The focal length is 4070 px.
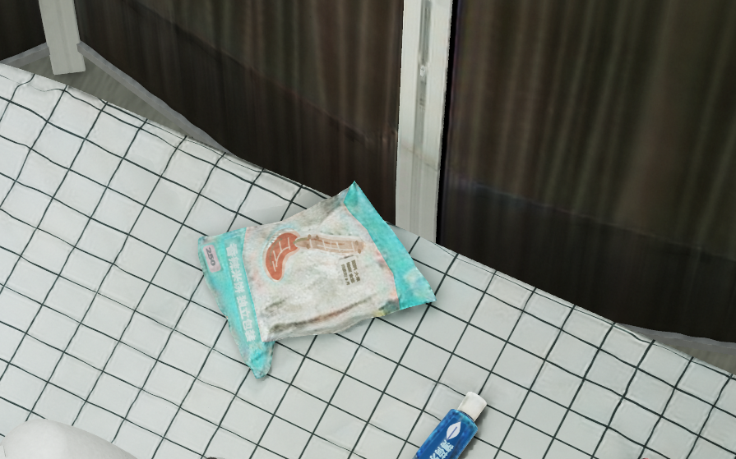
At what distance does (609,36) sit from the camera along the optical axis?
4.294 meters

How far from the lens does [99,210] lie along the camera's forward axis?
4.599 meters

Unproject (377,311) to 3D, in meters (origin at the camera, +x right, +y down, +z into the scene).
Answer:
(0.010, 0.091, 4.531)

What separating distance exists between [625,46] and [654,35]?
0.053m

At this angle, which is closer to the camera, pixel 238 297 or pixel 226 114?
pixel 238 297

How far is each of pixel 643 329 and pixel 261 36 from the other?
2.385 feet

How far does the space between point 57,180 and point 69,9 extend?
0.660 m

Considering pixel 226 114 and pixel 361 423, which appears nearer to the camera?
pixel 361 423

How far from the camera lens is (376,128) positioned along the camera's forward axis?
4784 mm

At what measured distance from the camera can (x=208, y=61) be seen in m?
5.027

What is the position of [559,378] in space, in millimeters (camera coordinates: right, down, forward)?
(213, 167, 4533)

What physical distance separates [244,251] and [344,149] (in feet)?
1.398

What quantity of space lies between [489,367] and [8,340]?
0.538m

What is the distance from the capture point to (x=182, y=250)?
4584mm

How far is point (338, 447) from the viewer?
4509mm

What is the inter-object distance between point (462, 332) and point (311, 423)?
0.199 metres

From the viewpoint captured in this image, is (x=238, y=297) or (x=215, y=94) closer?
(x=238, y=297)

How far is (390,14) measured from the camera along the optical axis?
173.75 inches

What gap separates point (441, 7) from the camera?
4.289 metres

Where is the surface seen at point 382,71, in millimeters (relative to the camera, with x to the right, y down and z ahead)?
(17, -179, 4590)

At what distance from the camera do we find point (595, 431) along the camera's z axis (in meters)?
4.513
